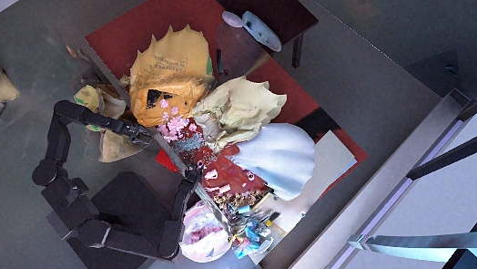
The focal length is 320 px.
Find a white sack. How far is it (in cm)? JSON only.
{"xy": [277, 159], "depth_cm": 163.2}
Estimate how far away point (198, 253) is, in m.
2.021
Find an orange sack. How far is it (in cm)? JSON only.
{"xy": [166, 73], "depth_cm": 197.4}
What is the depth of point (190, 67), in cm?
203.8
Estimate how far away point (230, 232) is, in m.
1.718
